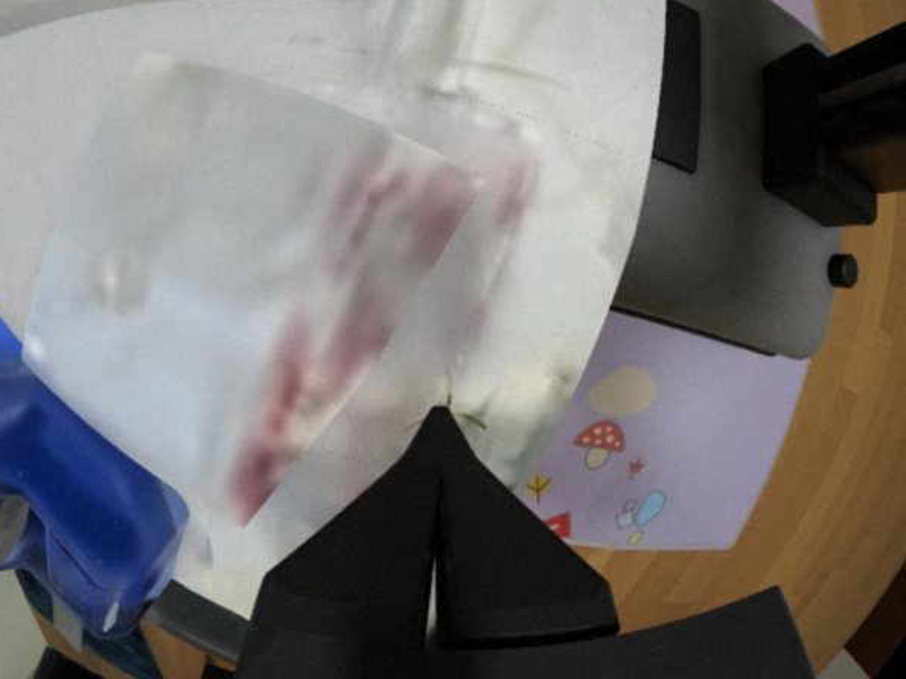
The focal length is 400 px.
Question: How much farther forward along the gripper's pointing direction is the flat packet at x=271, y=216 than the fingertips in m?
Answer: 0.017 m

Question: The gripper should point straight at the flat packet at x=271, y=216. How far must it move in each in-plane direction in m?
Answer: left by 0.048 m, then up by 0.055 m

